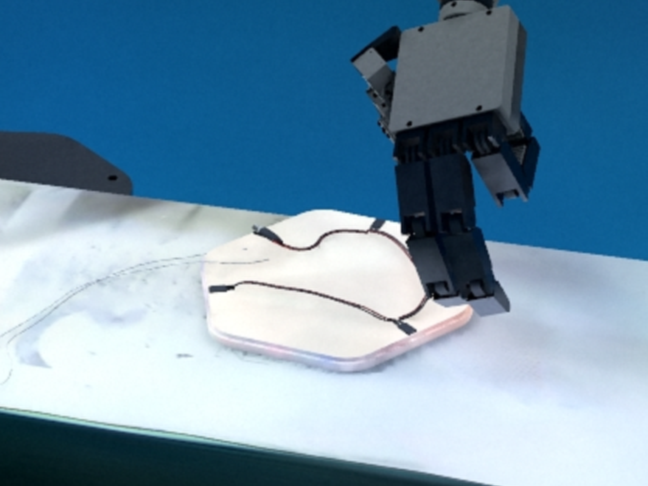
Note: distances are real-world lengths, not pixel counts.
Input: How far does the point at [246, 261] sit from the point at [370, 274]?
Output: about 0.11 meters
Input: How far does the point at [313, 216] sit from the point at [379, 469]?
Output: about 0.35 meters
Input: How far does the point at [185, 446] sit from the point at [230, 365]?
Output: about 0.11 meters
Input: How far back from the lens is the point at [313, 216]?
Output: about 1.89 meters
